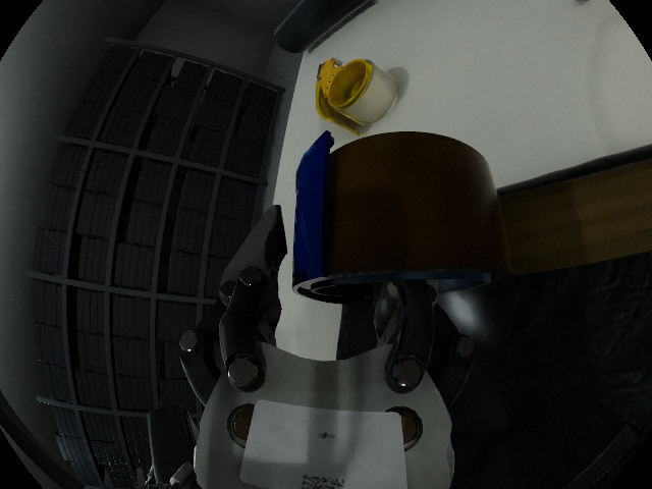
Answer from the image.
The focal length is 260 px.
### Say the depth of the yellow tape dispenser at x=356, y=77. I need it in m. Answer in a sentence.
In camera coordinates, the yellow tape dispenser at x=356, y=77 has a depth of 0.307 meters.

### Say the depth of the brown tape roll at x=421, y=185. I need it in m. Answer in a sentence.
In camera coordinates, the brown tape roll at x=421, y=185 has a depth of 0.071 meters.

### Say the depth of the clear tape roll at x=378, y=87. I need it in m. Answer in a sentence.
In camera coordinates, the clear tape roll at x=378, y=87 has a depth of 0.261 meters.

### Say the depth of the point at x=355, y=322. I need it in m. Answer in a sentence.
In camera coordinates, the point at x=355, y=322 has a depth of 0.210 meters.

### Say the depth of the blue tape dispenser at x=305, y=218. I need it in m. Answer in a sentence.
In camera coordinates, the blue tape dispenser at x=305, y=218 has a depth of 0.092 meters.

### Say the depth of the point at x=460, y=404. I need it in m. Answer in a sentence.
In camera coordinates, the point at x=460, y=404 has a depth of 0.122 meters.

